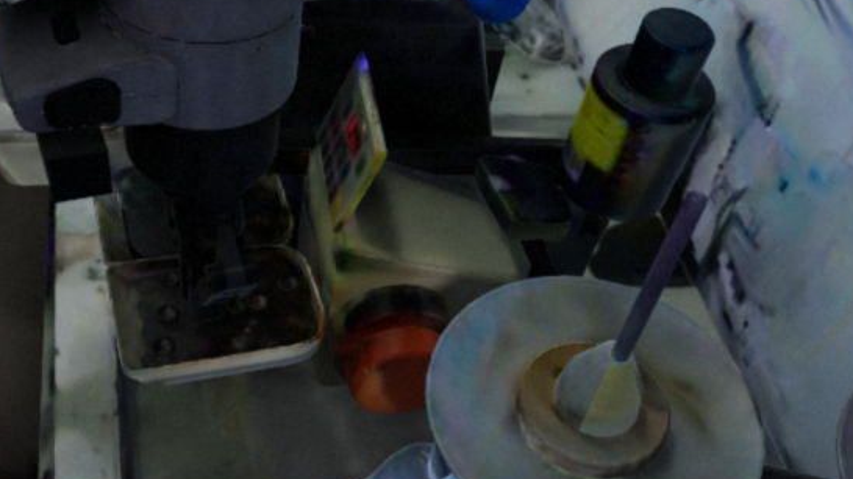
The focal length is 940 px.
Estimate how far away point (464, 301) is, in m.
0.638
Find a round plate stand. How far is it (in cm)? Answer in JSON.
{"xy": [605, 478], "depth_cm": 35.3}
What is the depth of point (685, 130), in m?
0.556
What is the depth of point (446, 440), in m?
0.351
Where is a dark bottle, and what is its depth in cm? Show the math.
Location: (610, 170)
Endpoints: (590, 213), (691, 12)
Size in the image = √((691 − 590)² + (213 − 12)²) = 225 px
Real size ≈ 13.4 cm
Depth = focal length × real size ÷ size in the image = 940 × 13.4 ÷ 225 = 56.0 cm
